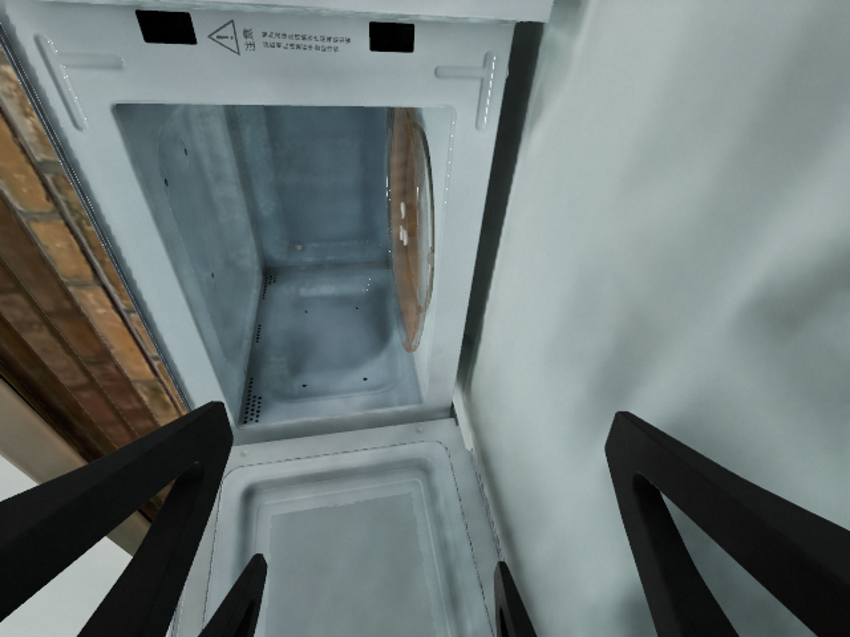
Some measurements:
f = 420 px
remaining stroke from the jaw tips to the turntable plate at column 413, row 198: 10.7 inches
TCP delta to the point at column 384, row 1: left by 0.7 inches, up by 4.1 inches, forward by 5.4 inches
forward reach from the fingertips to the point at column 179, row 369: 7.2 inches
depth to the point at column 658, row 24: 6.1 inches
required lateral move for the turntable plate at column 413, row 198: left
the point at column 179, row 369 lateral displacement from the gripper axis: left by 7.6 inches
planar gripper move to the point at column 658, row 24: right by 3.4 inches, up by 3.7 inches
